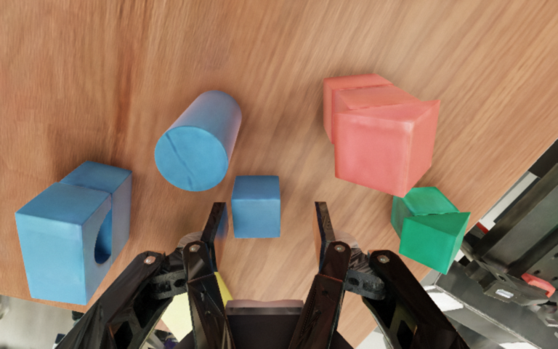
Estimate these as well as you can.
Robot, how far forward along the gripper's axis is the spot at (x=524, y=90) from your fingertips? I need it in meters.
0.023 meters.
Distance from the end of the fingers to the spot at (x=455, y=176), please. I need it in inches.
Distance is 5.1 inches.
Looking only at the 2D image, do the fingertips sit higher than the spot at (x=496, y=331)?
Yes.
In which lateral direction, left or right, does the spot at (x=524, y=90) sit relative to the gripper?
From what I can see, right.
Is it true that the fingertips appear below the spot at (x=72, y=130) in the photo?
Yes.
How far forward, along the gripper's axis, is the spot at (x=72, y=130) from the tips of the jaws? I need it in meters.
Roughly 0.015 meters ahead of the tips.
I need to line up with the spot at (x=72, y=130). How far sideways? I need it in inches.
4.7 inches left, more or less.
